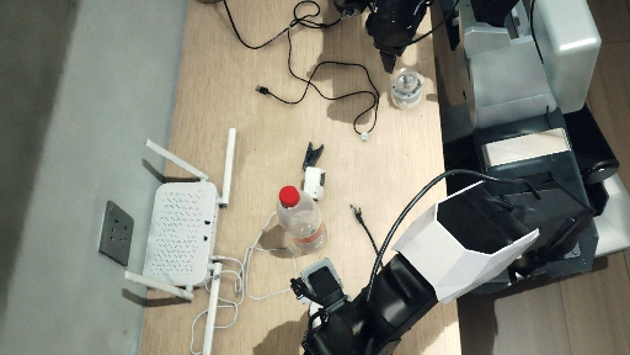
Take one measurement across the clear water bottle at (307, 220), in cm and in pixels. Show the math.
Physical span ≈ 6.3 cm
Edge pixels: (286, 232), (320, 213)
Span in pixels = √((320 - 286)² + (232 - 213)²) = 39 px
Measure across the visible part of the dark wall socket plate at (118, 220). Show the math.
Physical span ≈ 8.7 cm
Edge pixels: (112, 259), (120, 208)
Span in pixels = √((120 - 112)² + (259 - 208)²) = 52 px
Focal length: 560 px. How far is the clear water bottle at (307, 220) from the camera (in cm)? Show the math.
Distance = focal length × physical span / span in pixels = 560 × 6.3 / 39 = 90.5 cm
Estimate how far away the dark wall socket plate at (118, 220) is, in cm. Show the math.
Distance = focal length × physical span / span in pixels = 560 × 8.7 / 52 = 93.7 cm
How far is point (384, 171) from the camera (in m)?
1.06
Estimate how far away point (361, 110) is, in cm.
112.1
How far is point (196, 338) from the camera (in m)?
0.98
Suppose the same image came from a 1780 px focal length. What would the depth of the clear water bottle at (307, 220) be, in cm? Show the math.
Distance = focal length × physical span / span in pixels = 1780 × 6.3 / 39 = 287.5 cm
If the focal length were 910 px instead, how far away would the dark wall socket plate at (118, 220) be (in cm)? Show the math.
Distance = focal length × physical span / span in pixels = 910 × 8.7 / 52 = 152.2 cm
